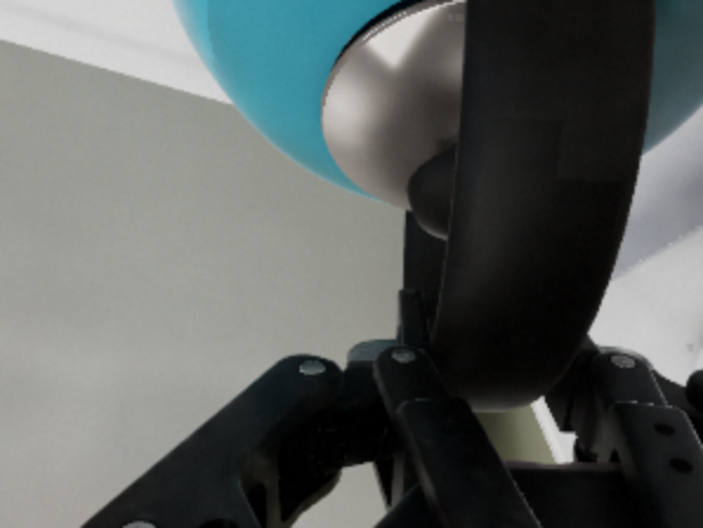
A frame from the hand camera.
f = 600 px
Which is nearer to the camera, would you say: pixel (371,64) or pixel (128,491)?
Pixel (128,491)
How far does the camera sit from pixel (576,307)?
Around 11.3 centimetres
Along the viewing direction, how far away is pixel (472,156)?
Around 10.3 centimetres
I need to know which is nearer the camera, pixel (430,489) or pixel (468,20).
Pixel (430,489)
